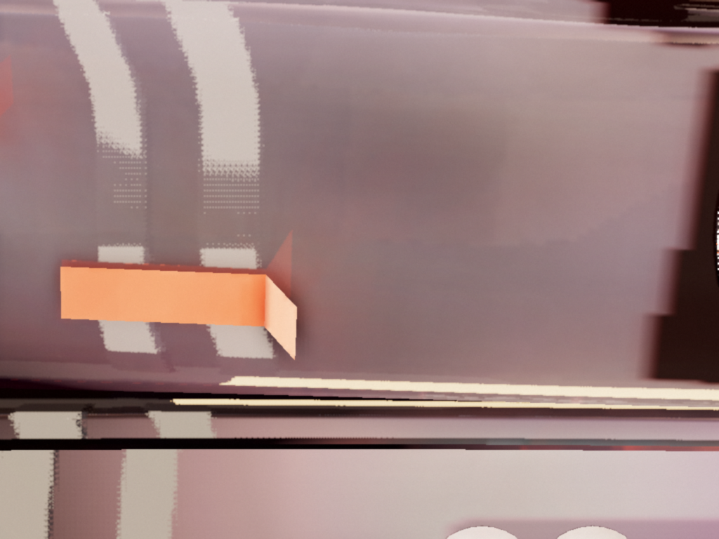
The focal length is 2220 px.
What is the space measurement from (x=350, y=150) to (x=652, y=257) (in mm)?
91

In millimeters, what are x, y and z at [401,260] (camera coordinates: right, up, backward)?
(12, 3, -618)

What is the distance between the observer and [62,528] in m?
0.709

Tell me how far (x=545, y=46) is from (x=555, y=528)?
7.69 inches

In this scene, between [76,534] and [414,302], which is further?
[76,534]

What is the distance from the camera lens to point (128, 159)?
1.987 feet

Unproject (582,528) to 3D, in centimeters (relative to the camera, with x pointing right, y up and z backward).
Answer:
(7.2, -8.4, -72.3)

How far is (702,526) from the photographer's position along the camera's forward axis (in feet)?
2.383

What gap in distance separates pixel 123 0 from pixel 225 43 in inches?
1.15

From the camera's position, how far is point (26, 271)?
2.031ft

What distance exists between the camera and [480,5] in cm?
58.5

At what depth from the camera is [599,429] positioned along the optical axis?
0.724 m

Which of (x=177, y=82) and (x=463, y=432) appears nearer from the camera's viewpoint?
(x=177, y=82)

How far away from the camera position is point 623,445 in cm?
72.6

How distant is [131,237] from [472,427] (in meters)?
0.157

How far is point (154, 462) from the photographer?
2.322 ft

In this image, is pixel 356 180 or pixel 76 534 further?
pixel 76 534
